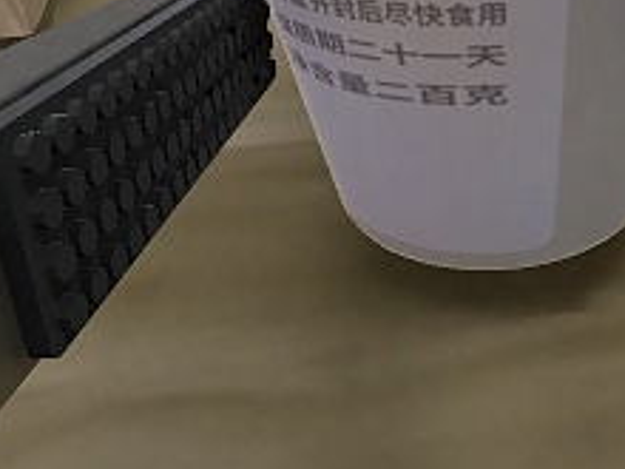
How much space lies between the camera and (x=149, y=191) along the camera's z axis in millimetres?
88

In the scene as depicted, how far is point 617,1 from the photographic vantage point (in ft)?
0.34

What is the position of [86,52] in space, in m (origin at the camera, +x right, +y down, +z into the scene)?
(-0.020, -0.017, 0.079)

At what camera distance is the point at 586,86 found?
11.4cm

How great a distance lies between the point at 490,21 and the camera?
10.6 centimetres

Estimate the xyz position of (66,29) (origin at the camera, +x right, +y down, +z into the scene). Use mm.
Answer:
(-24, -21, 86)

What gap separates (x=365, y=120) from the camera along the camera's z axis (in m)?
0.13

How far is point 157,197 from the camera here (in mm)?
88

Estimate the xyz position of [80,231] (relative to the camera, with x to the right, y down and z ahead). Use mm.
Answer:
(-18, -1, 73)

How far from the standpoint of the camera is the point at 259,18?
0.12 meters

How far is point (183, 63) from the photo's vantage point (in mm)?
96

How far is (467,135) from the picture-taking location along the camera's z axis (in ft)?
0.40
